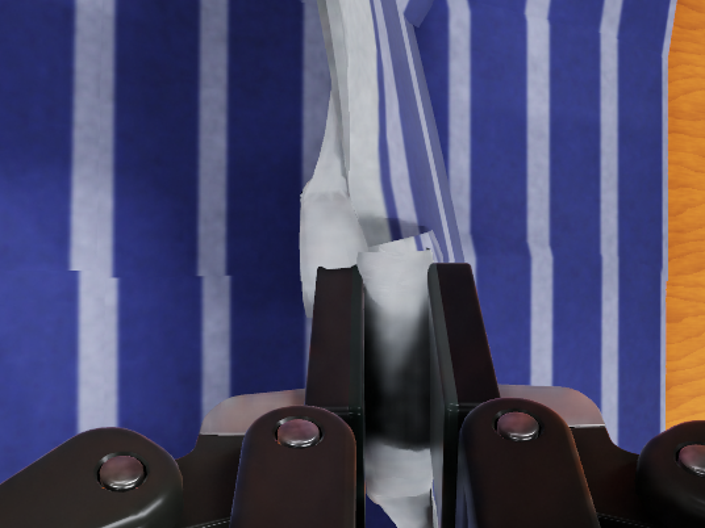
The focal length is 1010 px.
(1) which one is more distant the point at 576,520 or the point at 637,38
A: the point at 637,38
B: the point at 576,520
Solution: A
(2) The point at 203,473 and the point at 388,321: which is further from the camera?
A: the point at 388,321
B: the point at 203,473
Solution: A
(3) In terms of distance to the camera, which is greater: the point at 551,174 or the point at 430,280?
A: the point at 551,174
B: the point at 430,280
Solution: A
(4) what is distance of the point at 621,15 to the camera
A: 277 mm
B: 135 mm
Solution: A
